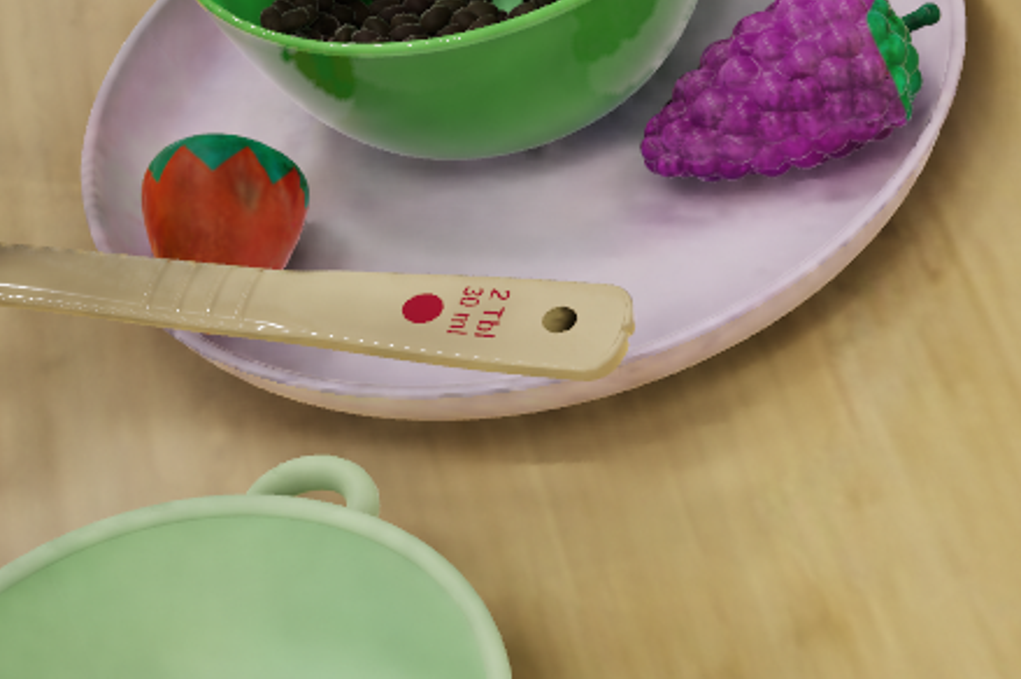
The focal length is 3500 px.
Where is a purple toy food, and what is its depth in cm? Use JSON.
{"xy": [803, 94], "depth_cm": 90.5}
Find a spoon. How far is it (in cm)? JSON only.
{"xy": [454, 326], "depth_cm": 82.2}
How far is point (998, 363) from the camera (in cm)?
86.6
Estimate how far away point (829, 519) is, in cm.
83.8
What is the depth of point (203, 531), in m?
0.807
